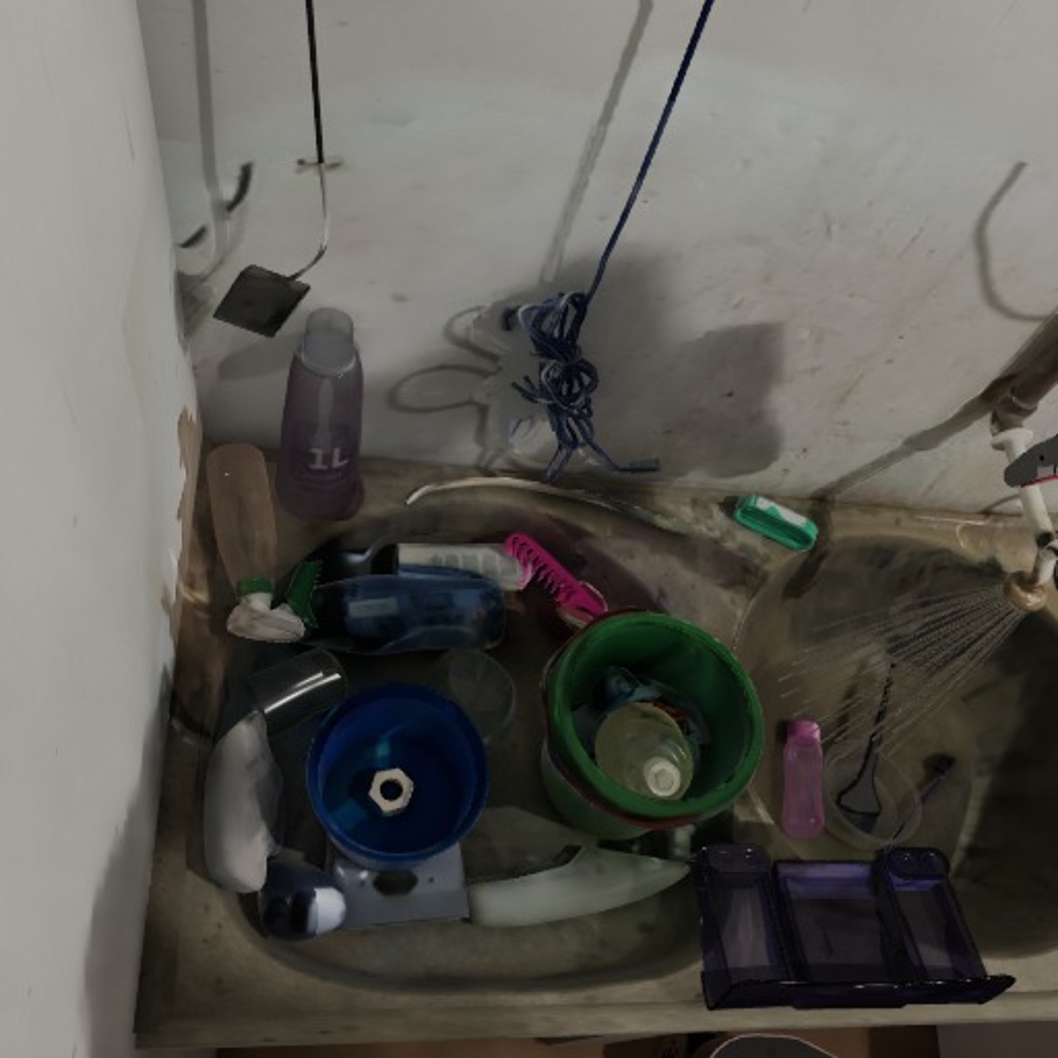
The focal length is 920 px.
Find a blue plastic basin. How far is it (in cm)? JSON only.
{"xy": [422, 730], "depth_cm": 92.8}
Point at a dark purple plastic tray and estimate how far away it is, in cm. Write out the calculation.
Pixel: (908, 920)
Endpoints: (701, 926), (966, 926)
Apparent size = 966 - 701 = 265 px
Physical size ~ 25.6 cm
Depth = focal length * physical size / apparent size = 920 * 25.6 / 265 = 88.9 cm
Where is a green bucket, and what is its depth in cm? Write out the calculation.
Pixel: (577, 784)
Endpoints: (622, 607), (670, 828)
Apparent size = sqrt((670 - 622)**2 + (828 - 607)**2) = 226 px
Physical size ~ 20.8 cm
Depth = focal length * physical size / apparent size = 920 * 20.8 / 226 = 84.7 cm
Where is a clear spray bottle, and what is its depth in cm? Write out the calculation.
Pixel: (244, 490)
Endpoints: (212, 520), (272, 510)
Apparent size = sqrt((272 - 212)**2 + (520 - 510)**2) = 61 px
Physical size ~ 5.9 cm
Depth = focal length * physical size / apparent size = 920 * 5.9 / 61 = 89.0 cm
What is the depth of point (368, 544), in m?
1.045
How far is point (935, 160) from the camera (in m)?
0.732
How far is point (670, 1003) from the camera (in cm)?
83.2
